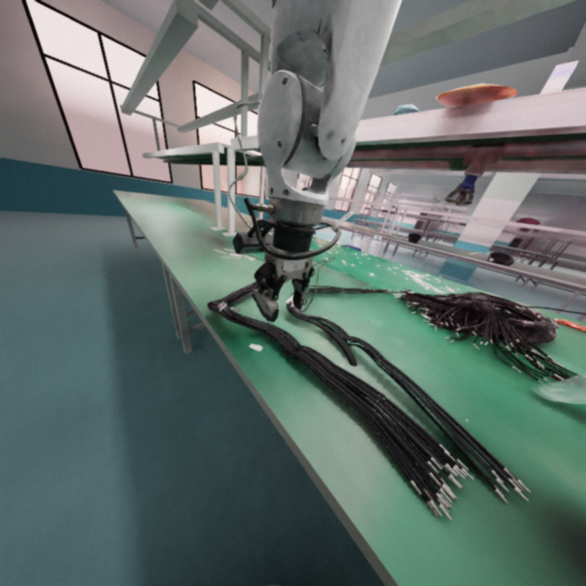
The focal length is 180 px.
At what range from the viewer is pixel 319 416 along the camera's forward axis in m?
0.247

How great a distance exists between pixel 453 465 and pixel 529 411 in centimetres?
25.2

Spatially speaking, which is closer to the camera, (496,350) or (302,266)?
(302,266)

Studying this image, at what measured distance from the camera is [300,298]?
1.059 feet

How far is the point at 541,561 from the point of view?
0.538 feet

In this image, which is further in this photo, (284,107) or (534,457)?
(534,457)

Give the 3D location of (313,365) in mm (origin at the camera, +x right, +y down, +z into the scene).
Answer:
(34, 120, 289)

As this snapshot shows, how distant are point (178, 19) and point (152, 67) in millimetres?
585

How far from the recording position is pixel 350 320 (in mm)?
468

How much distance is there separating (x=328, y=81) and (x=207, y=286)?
1.592 ft

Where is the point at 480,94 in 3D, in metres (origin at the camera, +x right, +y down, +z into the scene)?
(0.334, -0.354, 0.314)

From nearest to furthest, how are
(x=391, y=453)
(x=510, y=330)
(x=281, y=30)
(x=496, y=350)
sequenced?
1. (x=281, y=30)
2. (x=391, y=453)
3. (x=510, y=330)
4. (x=496, y=350)

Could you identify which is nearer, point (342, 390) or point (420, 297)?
point (342, 390)

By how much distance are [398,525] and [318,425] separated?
106mm

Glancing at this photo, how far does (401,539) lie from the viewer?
6.42 inches

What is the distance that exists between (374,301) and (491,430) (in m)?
0.371

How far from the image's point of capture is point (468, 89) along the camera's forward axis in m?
0.314

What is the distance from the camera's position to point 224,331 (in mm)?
363

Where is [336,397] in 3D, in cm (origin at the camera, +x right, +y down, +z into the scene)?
(6.7, 16.3, 27.5)

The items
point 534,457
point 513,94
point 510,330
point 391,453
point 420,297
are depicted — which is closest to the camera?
point 391,453

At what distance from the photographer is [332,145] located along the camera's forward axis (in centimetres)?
17.8

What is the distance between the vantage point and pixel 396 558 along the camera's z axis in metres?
0.154

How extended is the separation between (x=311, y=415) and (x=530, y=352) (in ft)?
1.564
